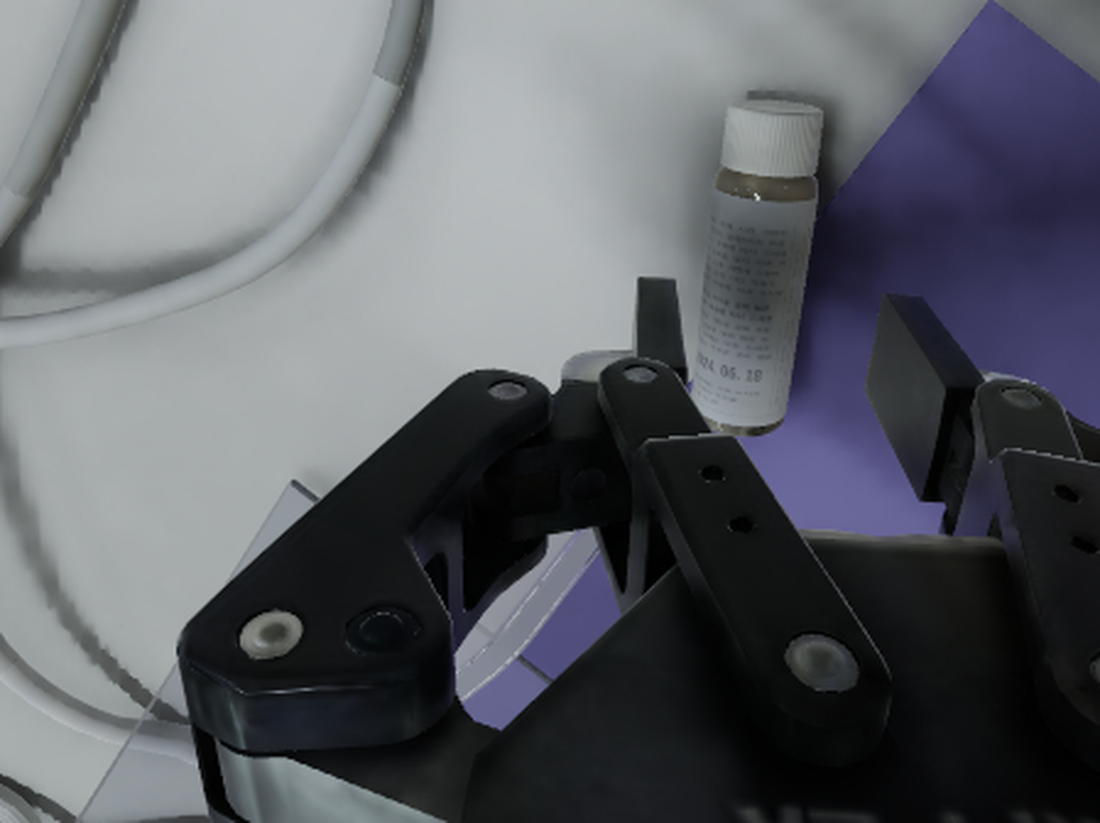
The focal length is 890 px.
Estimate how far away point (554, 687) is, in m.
0.08
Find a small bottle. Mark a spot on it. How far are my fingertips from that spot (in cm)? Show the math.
Where the fingertips would meet: pixel (770, 329), depth ≈ 17.2 cm
Small bottle: pixel (753, 204), depth ≈ 19.3 cm
Forward = object depth − fingertip depth = 19.3 − 17.2 = 2.1 cm
Right of the fingertips ≈ 0.0 cm
Down from the fingertips ≈ -2.7 cm
Distance = √(forward² + right² + down²) = √(2.1² + 0.0² + (-2.7)²) = 3.4 cm
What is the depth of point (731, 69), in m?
0.20
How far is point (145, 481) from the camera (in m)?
0.26
